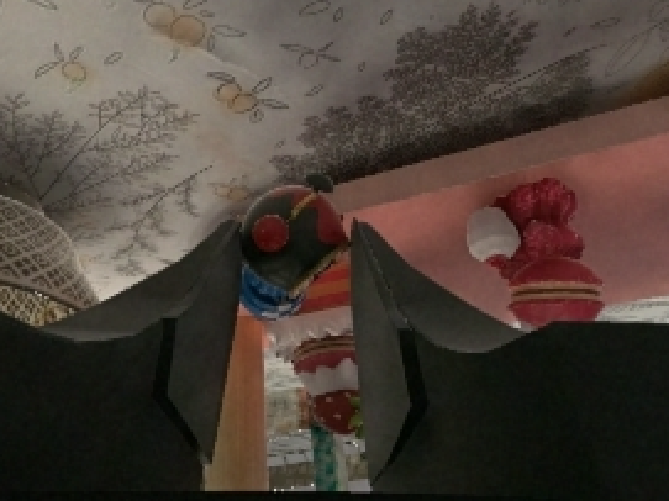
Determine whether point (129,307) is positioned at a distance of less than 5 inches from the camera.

yes

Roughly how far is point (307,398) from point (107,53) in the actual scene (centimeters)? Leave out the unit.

27.7

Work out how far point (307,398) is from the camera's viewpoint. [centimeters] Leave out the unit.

37.8

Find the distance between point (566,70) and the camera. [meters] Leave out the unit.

0.198

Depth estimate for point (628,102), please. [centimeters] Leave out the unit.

21.9

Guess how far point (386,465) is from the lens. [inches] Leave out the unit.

4.1

